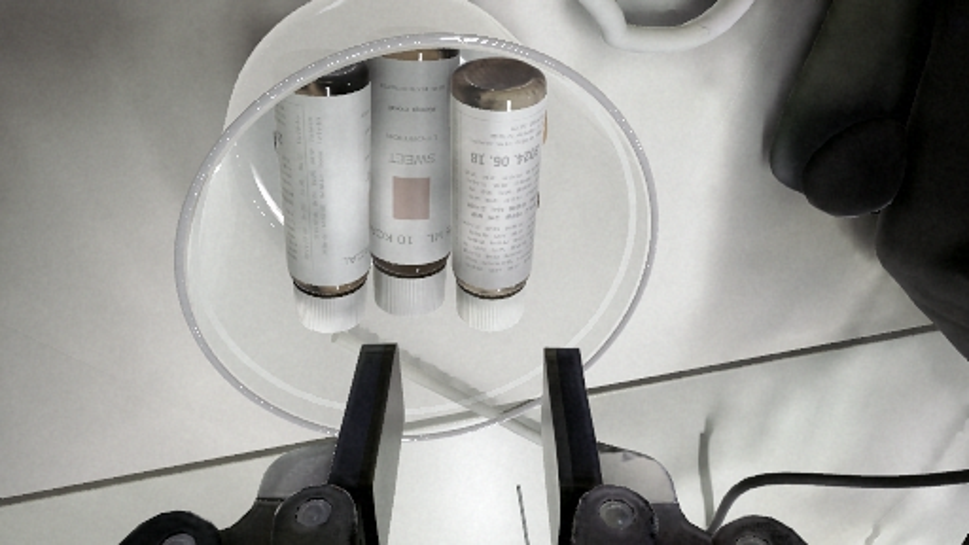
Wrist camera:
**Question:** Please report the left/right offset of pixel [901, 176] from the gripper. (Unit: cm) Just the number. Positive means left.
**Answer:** -15

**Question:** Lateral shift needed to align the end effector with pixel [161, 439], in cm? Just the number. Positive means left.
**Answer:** +12

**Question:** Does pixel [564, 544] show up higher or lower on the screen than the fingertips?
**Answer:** lower

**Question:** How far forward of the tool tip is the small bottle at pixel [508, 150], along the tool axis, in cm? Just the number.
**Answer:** 5

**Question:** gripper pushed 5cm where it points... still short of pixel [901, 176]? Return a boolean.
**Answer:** true

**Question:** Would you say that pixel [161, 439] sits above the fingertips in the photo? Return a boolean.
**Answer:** false

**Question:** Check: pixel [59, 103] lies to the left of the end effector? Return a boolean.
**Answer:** true

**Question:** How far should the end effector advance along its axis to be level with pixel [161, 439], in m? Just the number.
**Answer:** 0.09

